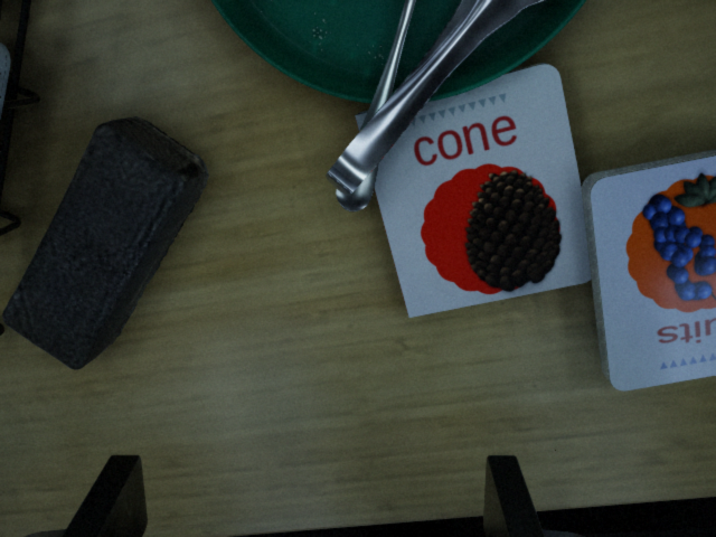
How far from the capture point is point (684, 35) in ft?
0.973

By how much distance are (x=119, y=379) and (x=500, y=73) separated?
0.262 metres

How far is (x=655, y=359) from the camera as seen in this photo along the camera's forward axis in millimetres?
317

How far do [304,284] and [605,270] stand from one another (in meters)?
0.144

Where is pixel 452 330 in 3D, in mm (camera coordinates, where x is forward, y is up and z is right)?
(355, -31, 47)

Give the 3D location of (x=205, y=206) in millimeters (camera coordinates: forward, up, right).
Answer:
(357, 31, -77)

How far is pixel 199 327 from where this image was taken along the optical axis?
37.9cm

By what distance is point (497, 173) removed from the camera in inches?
12.36

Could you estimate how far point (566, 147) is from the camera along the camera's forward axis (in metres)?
0.305

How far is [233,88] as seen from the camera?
13.24 inches

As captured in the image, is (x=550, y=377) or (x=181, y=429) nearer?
(x=550, y=377)

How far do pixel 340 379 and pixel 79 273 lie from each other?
141 mm

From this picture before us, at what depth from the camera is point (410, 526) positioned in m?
0.733

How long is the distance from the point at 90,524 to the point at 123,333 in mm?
250

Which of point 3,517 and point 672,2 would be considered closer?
point 672,2

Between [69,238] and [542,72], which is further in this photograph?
[69,238]

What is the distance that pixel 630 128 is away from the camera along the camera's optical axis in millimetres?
312
